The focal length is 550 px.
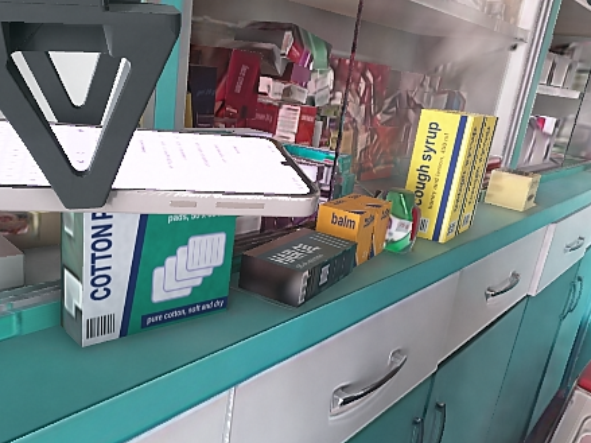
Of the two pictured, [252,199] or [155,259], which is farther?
[155,259]

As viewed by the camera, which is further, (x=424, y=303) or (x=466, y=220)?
(x=466, y=220)

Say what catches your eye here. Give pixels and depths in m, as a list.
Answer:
- counter door (553,296): 1.508 m
- tall yellow box (453,147): 0.753 m
- white cabinet drawer (291,420): 0.533 m
- small green white packet (400,222): 0.687 m

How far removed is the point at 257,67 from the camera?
75.6 cm

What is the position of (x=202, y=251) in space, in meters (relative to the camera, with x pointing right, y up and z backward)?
(-0.074, -0.024, -0.433)

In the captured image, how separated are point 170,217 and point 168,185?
18.3 cm

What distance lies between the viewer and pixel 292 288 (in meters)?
0.497

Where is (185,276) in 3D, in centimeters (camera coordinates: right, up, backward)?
(-8.7, -4.3, -42.8)

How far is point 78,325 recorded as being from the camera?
37.9 cm

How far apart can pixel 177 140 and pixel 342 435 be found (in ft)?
1.594

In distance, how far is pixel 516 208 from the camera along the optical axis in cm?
107.4

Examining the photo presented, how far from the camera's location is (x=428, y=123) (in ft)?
2.507

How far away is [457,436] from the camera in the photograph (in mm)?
1115

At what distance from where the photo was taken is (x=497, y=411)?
1382mm

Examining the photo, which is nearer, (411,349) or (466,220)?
(411,349)

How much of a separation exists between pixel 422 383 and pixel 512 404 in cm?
81.7

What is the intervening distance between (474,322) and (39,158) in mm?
917

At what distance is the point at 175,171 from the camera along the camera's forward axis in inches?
9.37
